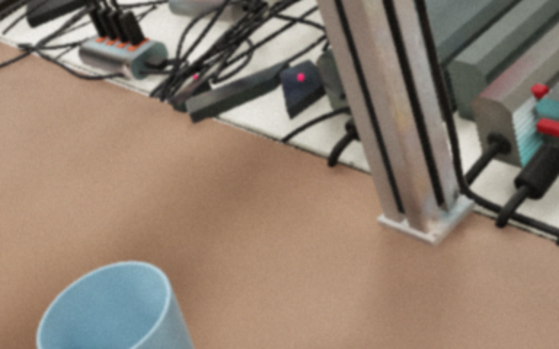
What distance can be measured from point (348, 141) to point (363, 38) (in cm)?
18.7

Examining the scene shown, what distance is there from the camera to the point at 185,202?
29.42 inches

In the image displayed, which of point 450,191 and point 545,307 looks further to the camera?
point 450,191

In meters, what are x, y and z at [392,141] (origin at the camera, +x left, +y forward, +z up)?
(-0.072, 0.580, 0.021)

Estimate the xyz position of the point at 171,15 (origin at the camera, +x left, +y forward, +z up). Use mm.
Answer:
(127, 1052, 186)

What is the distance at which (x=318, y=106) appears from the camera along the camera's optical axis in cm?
80.2

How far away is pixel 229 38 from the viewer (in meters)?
0.902

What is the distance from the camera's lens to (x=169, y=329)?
483 mm

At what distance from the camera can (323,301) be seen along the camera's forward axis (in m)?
0.609

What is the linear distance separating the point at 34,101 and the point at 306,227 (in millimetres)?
441

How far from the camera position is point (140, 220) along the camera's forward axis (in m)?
0.748

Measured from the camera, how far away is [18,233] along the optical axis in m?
0.790

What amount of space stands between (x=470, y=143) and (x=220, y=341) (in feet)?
0.807

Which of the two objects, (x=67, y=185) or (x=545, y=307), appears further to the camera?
(x=67, y=185)

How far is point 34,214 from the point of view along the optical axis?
0.806 meters

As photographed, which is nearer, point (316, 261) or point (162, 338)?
point (162, 338)

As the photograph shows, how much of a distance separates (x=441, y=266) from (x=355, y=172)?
133 mm
